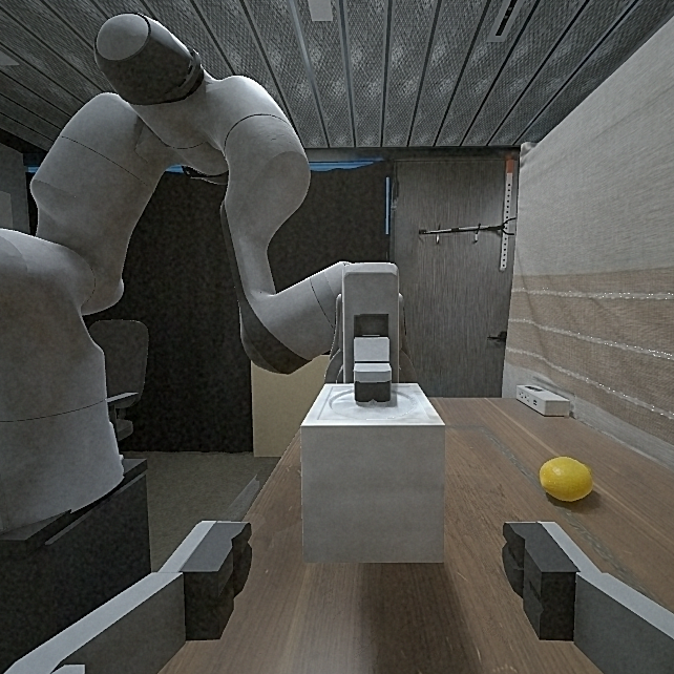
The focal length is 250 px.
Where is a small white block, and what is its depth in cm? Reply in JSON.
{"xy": [381, 508], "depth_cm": 9.4}
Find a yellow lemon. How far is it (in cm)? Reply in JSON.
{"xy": [573, 476], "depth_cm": 37.9}
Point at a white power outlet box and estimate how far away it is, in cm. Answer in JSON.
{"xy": [555, 408], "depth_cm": 69.9}
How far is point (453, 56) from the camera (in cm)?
125.2
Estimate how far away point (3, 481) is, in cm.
32.2
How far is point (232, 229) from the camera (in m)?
0.329
